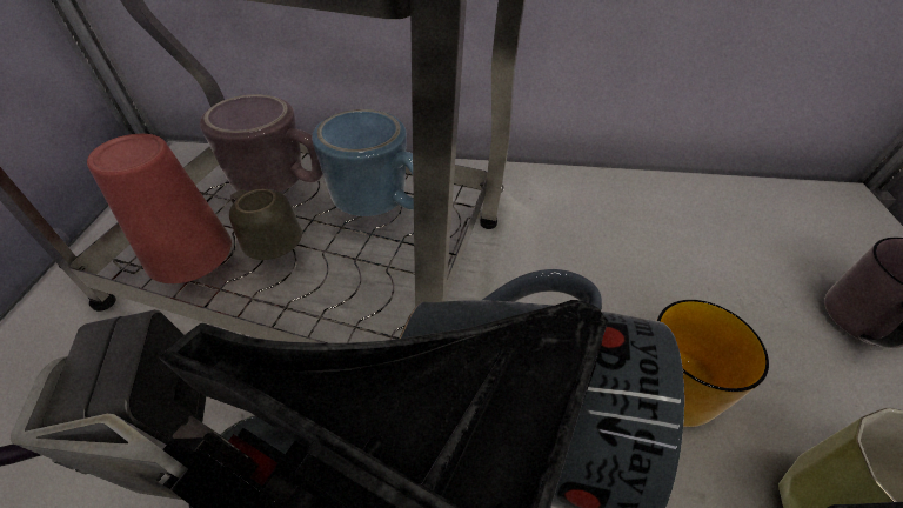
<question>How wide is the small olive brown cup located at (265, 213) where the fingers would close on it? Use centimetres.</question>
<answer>6.2 cm</answer>
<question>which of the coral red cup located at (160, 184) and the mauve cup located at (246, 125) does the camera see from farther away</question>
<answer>the mauve cup</answer>
